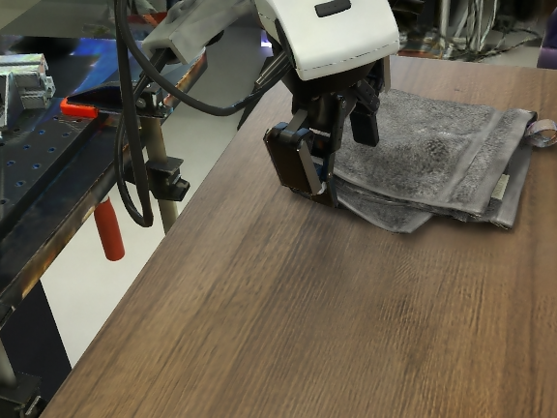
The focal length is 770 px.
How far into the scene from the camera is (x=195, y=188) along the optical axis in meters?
1.937

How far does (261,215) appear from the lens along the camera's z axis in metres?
0.652

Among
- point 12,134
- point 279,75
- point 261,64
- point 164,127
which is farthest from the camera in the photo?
point 261,64

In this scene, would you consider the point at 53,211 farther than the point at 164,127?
No

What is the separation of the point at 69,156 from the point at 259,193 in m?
0.168

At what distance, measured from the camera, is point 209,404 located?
494 mm

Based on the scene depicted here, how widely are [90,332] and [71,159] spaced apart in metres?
0.953

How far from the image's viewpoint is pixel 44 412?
49.7 centimetres

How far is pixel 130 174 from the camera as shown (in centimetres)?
73.6

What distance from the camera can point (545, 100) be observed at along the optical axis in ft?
2.548

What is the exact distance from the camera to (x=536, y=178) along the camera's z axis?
0.670 meters

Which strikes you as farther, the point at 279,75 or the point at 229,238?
the point at 229,238

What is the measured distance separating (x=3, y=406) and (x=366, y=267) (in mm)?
279

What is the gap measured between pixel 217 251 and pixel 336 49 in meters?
0.229

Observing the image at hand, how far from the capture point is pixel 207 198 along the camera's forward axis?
2.218 feet

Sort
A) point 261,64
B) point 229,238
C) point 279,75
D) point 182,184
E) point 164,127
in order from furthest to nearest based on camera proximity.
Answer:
1. point 261,64
2. point 164,127
3. point 182,184
4. point 229,238
5. point 279,75

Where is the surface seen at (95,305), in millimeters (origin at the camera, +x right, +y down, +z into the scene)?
(-386, 203, 1614)

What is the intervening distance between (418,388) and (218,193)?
270 mm

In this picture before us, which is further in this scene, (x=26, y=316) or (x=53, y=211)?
(x=26, y=316)

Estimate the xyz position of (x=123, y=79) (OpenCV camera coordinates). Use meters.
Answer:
(-0.088, -0.073, 0.432)

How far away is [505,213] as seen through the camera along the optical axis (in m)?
0.620

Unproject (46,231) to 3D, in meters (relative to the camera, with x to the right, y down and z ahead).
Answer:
(-0.177, 0.017, 0.584)

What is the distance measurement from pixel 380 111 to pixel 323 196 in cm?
15.8
